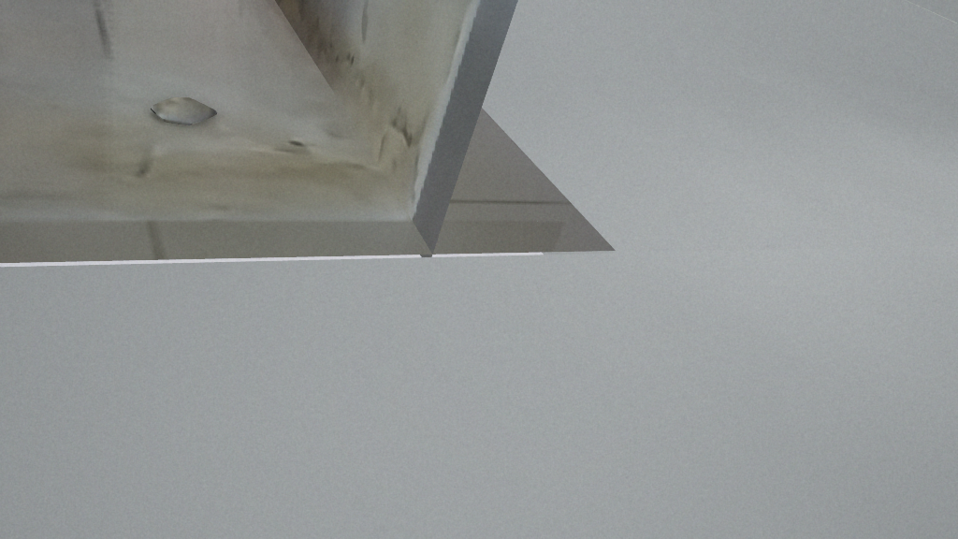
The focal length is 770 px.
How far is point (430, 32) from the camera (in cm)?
44.1
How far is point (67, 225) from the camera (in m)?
0.366
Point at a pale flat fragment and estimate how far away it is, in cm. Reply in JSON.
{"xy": [191, 109], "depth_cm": 48.5}
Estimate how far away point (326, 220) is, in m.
0.435
